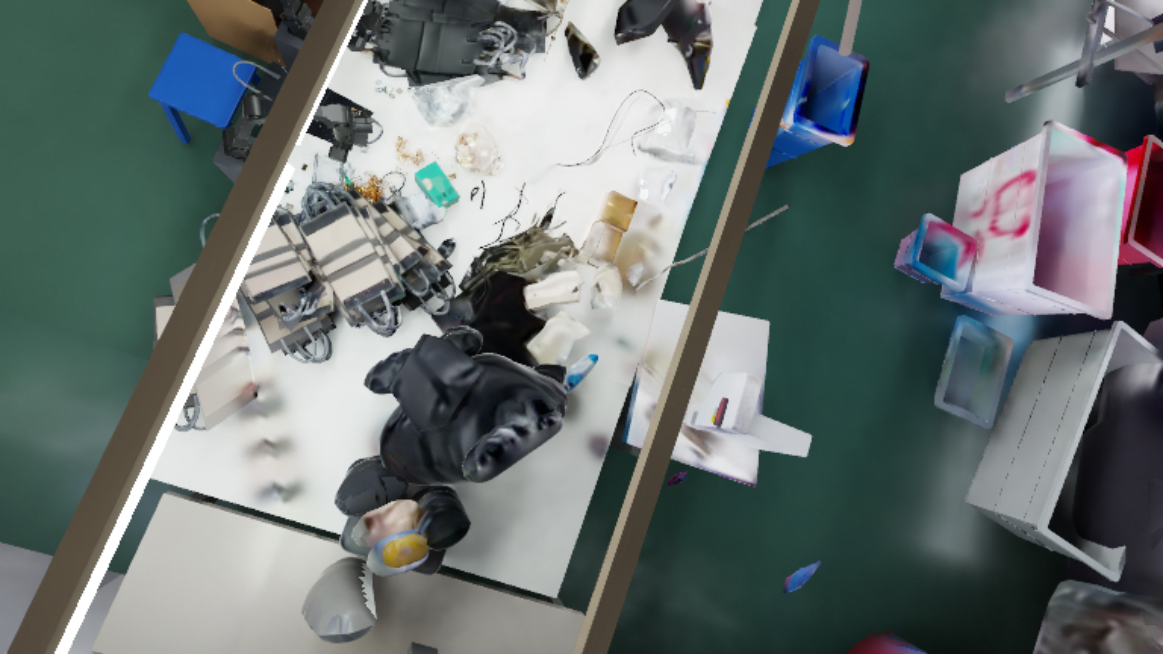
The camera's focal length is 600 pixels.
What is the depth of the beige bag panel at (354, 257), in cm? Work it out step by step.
Physical size ≈ 19.2 cm
Opposite edges: (324, 275), (373, 246)
Apparent size = √((373 − 324)² + (275 − 246)²) = 57 px
Distance from the camera = focal length × physical size ÷ apparent size = 600 × 19.2 ÷ 57 = 202.1 cm
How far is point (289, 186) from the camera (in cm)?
221.8
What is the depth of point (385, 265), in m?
2.104
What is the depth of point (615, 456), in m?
3.208
